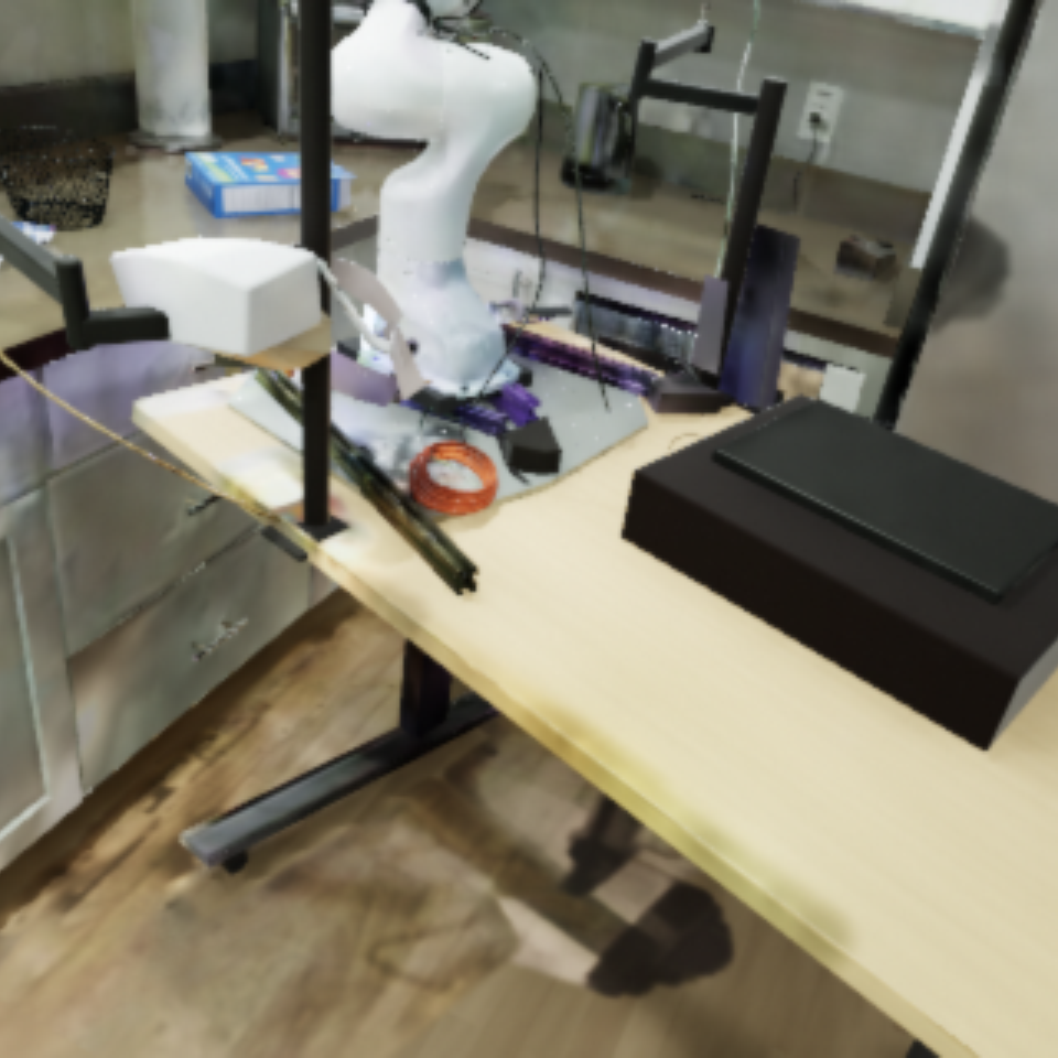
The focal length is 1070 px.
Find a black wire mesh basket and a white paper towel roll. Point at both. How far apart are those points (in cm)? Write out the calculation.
Black wire mesh basket: at (21, 209), depth ≈ 165.0 cm
White paper towel roll: at (180, 117), depth ≈ 201.9 cm
Offset across the image ≈ 30.6 cm
Depth offset = 201.9 − 165.0 = 36.9 cm
Total distance = √(offset across the image² + depth offset²) = √(30.6² + 36.9²) = 47.9 cm
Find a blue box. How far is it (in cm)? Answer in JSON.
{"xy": [279, 190], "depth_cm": 178.6}
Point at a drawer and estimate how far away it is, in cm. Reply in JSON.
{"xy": [166, 636], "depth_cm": 177.6}
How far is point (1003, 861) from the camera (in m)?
0.877
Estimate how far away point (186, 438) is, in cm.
126.3
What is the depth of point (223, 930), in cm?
168.3
